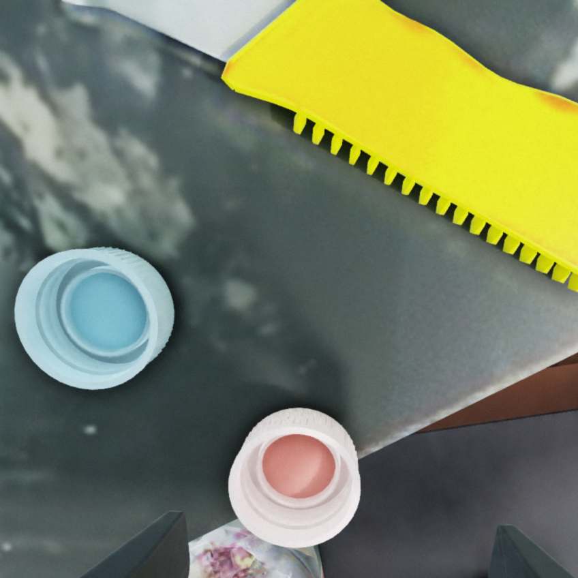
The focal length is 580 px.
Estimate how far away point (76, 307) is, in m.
0.141
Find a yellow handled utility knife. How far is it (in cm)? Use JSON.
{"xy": [464, 118], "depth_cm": 12.3}
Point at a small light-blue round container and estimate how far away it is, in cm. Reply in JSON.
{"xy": [118, 298], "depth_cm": 14.1}
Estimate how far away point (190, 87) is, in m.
0.133
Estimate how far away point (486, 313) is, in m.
0.146
